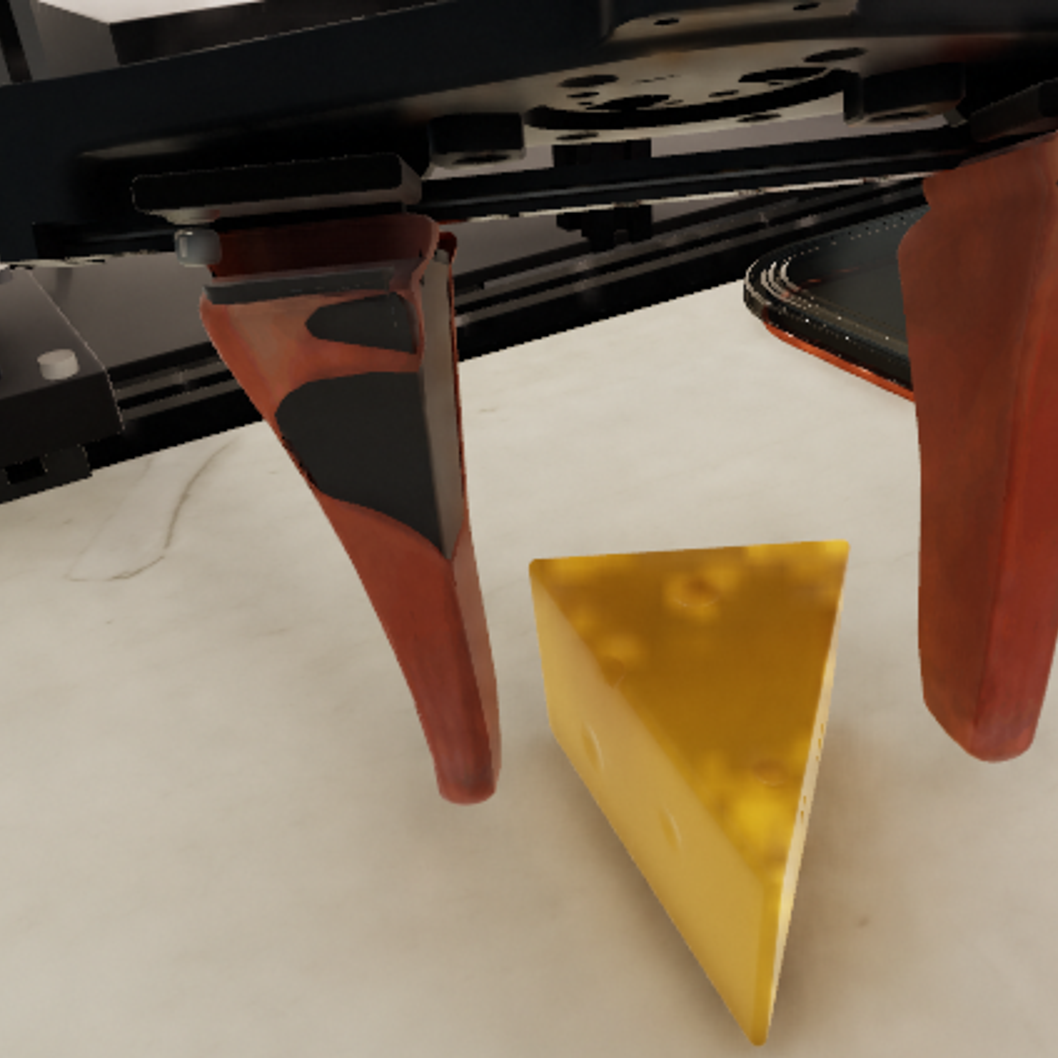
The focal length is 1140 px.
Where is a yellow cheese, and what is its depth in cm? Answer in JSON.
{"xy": [667, 754], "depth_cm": 14.2}
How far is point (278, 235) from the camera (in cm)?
13.0
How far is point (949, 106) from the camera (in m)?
0.130
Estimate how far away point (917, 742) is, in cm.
18.8
